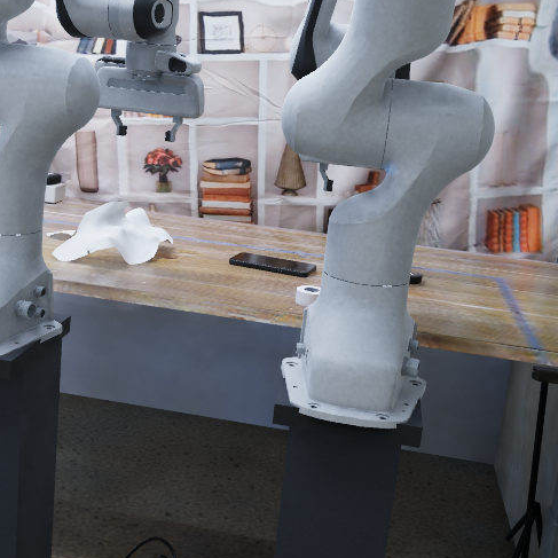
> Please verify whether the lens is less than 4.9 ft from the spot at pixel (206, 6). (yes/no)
no
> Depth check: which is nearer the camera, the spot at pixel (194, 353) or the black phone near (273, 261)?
the black phone near (273, 261)
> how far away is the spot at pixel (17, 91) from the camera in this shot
~3.4 ft
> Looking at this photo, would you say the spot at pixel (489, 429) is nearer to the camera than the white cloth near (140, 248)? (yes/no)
no
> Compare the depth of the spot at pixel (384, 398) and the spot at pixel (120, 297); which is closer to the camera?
the spot at pixel (384, 398)
